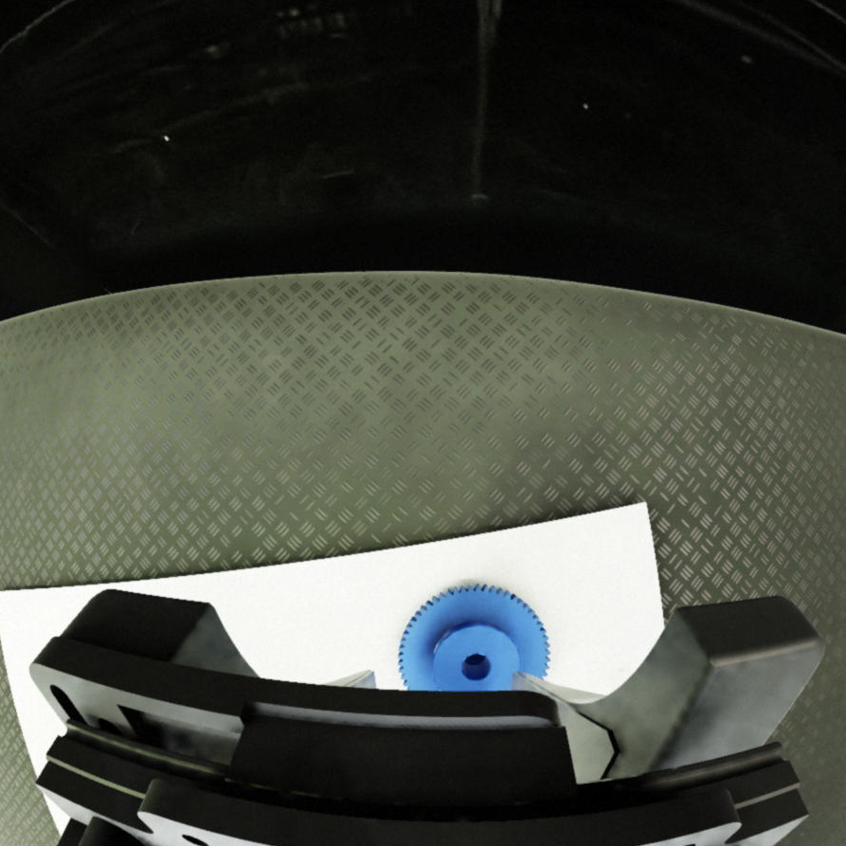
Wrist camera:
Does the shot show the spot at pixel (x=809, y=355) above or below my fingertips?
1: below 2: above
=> 2
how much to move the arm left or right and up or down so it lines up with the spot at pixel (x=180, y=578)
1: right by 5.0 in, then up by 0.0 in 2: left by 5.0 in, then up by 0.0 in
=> 2
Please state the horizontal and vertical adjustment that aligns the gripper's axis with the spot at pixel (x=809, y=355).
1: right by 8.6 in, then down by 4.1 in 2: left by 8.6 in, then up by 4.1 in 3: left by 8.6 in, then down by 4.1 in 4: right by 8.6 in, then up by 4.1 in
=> 4
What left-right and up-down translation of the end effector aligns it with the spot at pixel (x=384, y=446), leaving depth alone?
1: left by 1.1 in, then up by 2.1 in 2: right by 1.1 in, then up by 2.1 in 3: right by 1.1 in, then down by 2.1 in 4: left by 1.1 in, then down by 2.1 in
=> 1
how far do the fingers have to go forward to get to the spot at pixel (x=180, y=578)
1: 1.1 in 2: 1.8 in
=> 2
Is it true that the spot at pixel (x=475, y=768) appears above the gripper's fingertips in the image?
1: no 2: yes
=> 1
